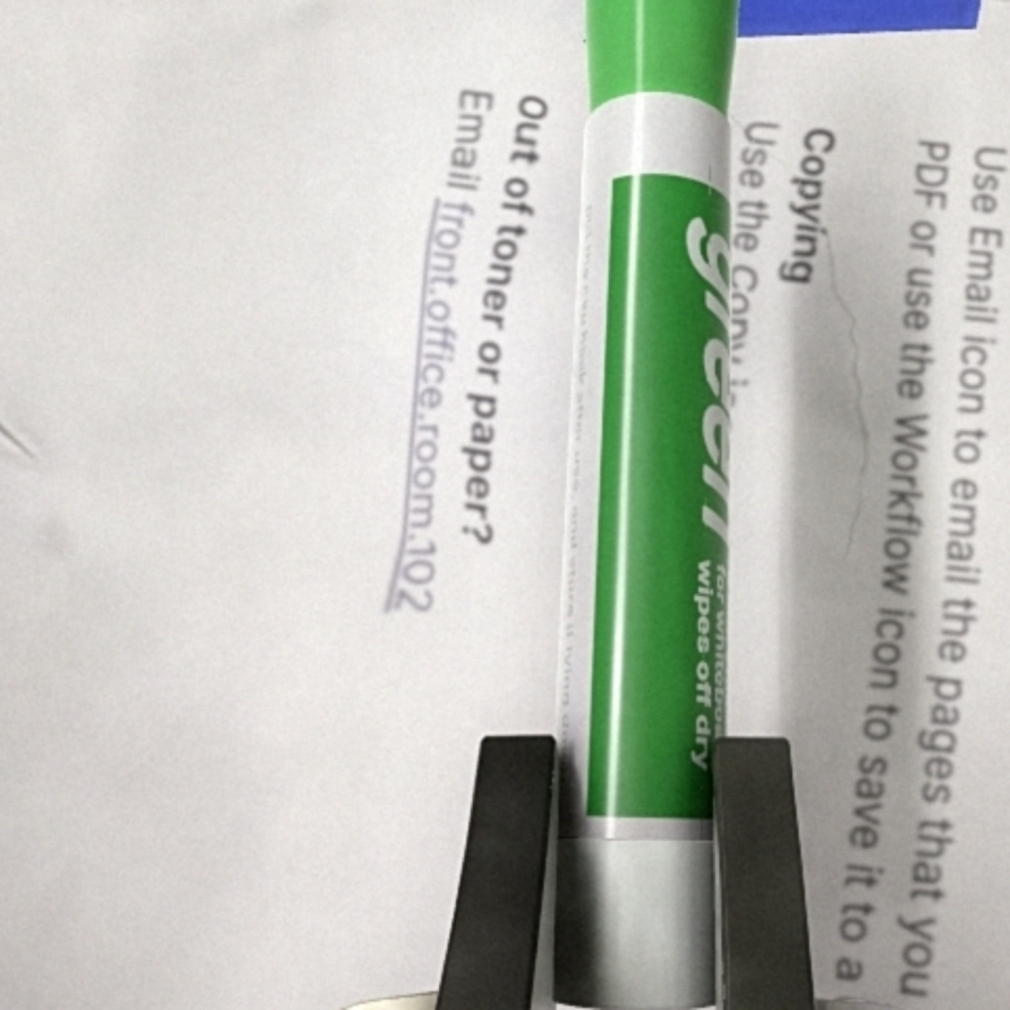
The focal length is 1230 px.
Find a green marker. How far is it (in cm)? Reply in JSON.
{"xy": [643, 889], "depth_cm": 11.2}
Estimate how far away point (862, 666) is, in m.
0.172
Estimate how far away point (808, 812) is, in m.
0.167
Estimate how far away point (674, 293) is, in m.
0.125
